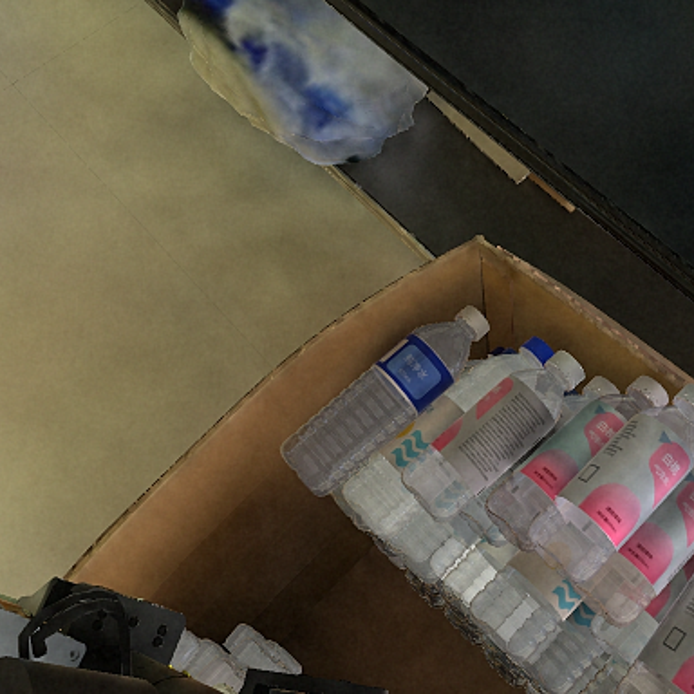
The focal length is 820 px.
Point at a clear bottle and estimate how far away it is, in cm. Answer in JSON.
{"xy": [346, 443], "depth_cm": 71.8}
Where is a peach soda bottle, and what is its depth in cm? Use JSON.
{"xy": [532, 396], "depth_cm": 65.3}
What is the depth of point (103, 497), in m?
1.11
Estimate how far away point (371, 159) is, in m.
1.22
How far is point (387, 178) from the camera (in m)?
1.20
